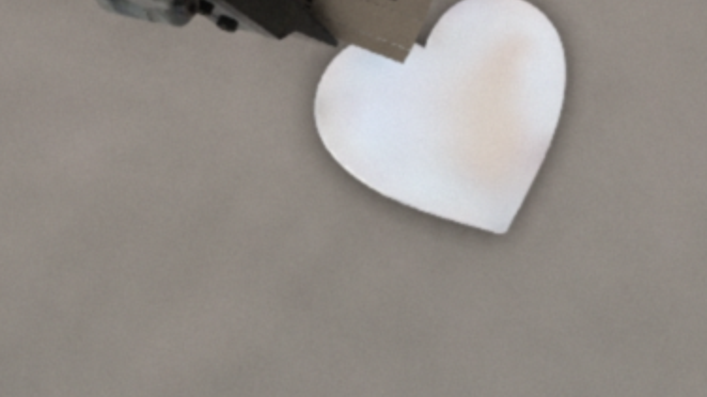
From the lens, the white heart seen at (487, 115) is about 311 mm away.
Point (576, 47) appears at a camera distance of 324 mm.
Point (98, 296) lies at roughly 307 mm from the camera.
